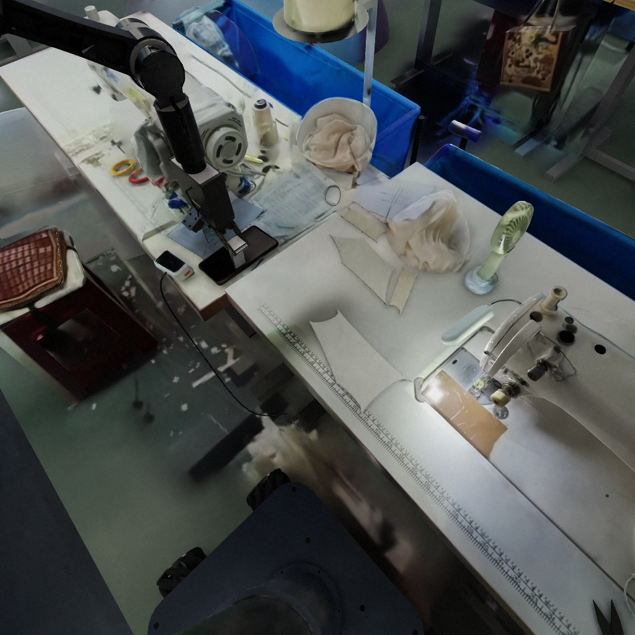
The white sewing machine at column 550, row 418 — depth in cm? Answer: 62.6 cm.
What's the camera's distance to point column 356, row 356 in cm? Answer: 69.1 cm.
how far away is the white fabric panel at column 354, row 260 from the dark red stool at column 19, row 331
Give it in cm. Answer: 103.3 cm.
distance the white sewing machine at column 550, row 418 and point column 488, row 328
Give it in cm. Answer: 17.1 cm.
